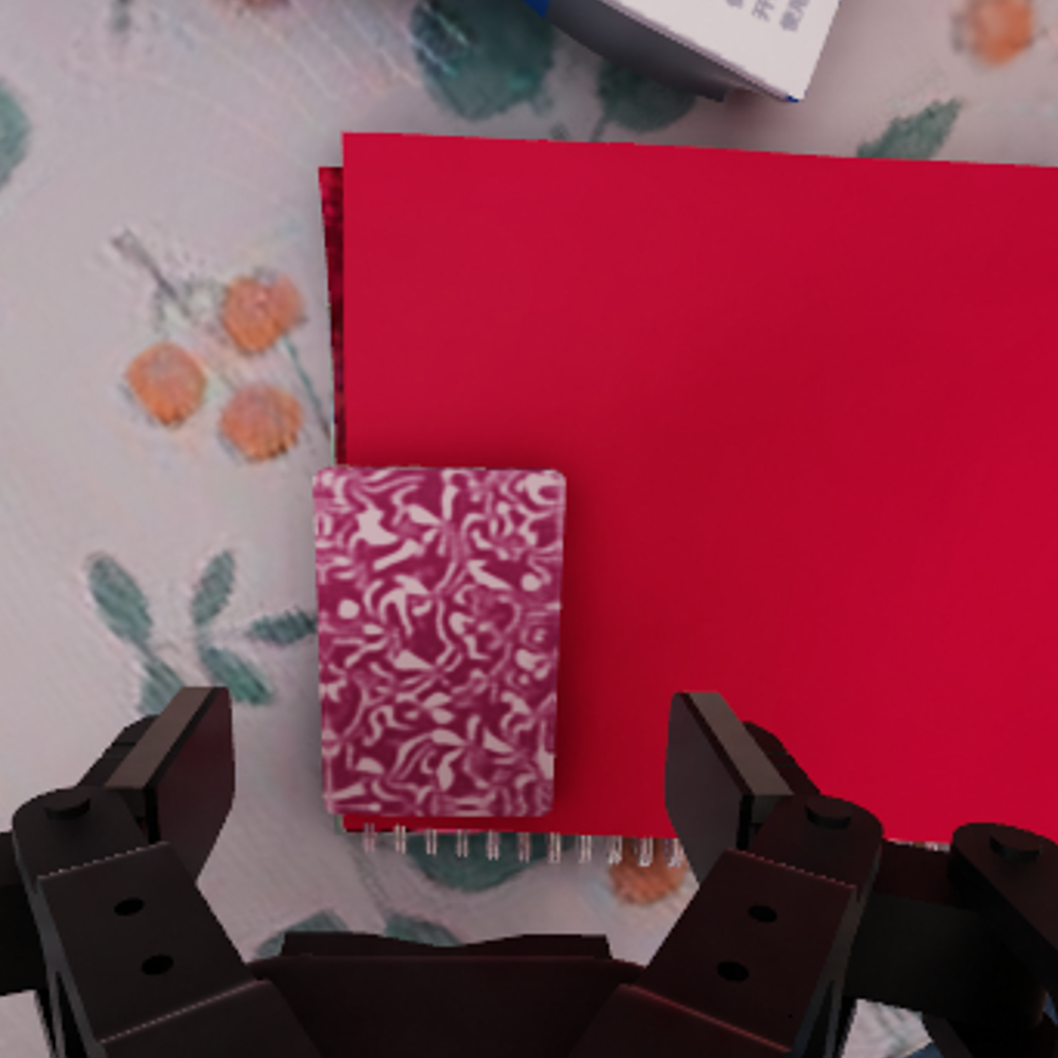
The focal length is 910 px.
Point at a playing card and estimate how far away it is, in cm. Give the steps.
Pixel: (422, 700)
Edge pixels: (439, 470), (439, 816)
Apparent size = 816 − 470 = 346 px
True size ≈ 8.7 cm
Distance = focal length × true size / apparent size = 910 × 8.7 / 346 = 22.9 cm
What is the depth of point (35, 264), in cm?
22.2
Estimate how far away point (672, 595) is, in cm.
22.3
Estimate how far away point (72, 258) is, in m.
0.222
